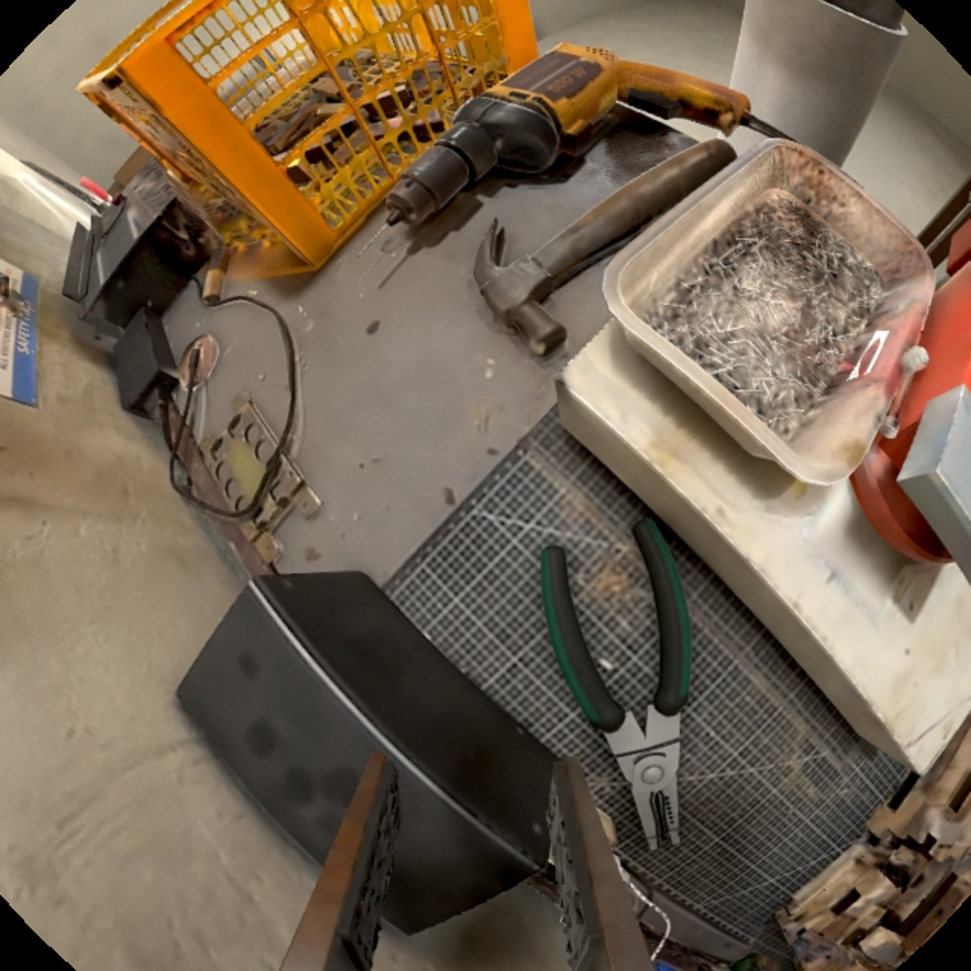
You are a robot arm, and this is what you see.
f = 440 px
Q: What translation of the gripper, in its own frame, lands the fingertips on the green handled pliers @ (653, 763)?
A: Right 9.8 centimeters, down 9.0 centimeters, forward 9.7 centimeters.
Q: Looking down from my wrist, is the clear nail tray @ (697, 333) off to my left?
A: No.
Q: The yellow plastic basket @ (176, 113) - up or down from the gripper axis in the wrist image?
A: Up.
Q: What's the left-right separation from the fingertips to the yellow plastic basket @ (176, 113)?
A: Left 17.0 centimeters.
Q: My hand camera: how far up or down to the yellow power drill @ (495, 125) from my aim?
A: Up 31.5 centimeters.
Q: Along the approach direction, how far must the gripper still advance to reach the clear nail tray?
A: Around 8.3 centimeters.
